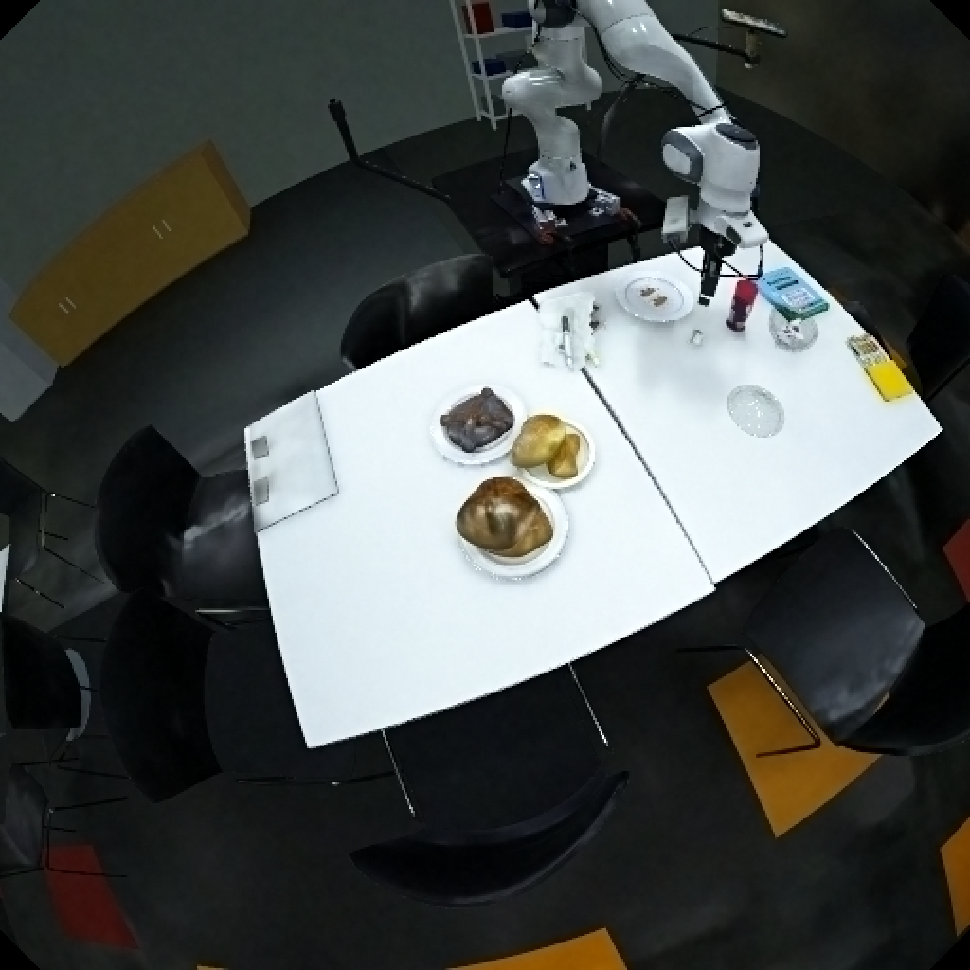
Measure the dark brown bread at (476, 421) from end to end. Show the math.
Real size ≈ 12.6 cm
Edges: (449, 439), (505, 404)
Size in pixels = √((505 − 449)² + (439 − 404)²) = 66 px
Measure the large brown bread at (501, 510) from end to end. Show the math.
Real size ≈ 12.6 cm
Edges: (471, 545), (524, 485)
Size in pixels = √((524 − 471)² + (545 − 485)²) = 80 px
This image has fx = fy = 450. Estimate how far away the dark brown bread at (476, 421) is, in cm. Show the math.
Depth = focal length × real size ÷ size in pixels = 450 × 12.6 ÷ 66 = 85.9 cm
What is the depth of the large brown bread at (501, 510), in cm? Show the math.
Depth = focal length × real size ÷ size in pixels = 450 × 12.6 ÷ 80 = 70.9 cm
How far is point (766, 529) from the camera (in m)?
0.678
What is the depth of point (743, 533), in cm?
68.4
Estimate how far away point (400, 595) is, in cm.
74.7
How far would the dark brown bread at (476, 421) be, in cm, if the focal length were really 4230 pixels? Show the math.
Depth = focal length × real size ÷ size in pixels = 4230 × 12.6 ÷ 66 = 807.5 cm
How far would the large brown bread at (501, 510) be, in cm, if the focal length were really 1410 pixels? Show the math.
Depth = focal length × real size ÷ size in pixels = 1410 × 12.6 ÷ 80 = 222.1 cm
